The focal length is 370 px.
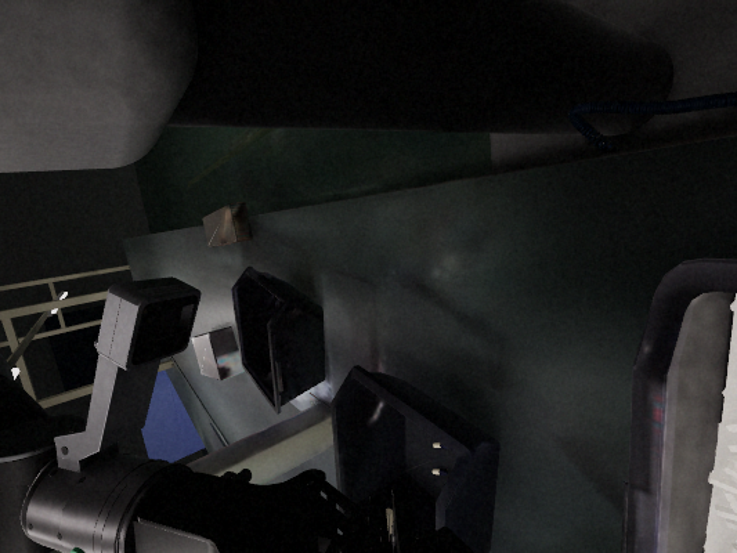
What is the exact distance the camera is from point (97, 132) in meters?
0.156

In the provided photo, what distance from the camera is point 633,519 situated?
123mm

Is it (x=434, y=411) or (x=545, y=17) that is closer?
(x=434, y=411)

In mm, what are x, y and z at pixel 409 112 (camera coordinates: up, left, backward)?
(123, -31, -274)

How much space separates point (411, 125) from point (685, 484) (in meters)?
0.271

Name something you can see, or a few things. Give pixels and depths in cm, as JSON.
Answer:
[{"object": "beige rectangular block", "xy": [238, 228], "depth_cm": 58.4}, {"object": "shiny rectangular block", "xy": [220, 357], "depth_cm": 80.6}, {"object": "black bin", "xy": [274, 362], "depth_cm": 41.1}]

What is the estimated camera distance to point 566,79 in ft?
1.133

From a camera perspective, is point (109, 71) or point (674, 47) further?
point (674, 47)

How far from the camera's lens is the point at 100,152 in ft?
0.627

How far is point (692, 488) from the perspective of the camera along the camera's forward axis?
0.460ft

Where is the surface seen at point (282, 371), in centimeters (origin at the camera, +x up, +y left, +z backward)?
(-11.1, 10.1, -43.0)

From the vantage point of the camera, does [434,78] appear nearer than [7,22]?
No

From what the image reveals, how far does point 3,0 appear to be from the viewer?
0.103 m

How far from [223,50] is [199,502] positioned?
9.46 inches

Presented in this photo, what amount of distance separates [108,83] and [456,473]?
9.85 inches

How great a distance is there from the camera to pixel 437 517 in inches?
8.61

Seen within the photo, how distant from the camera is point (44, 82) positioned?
11.9 centimetres

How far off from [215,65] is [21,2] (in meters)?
0.080
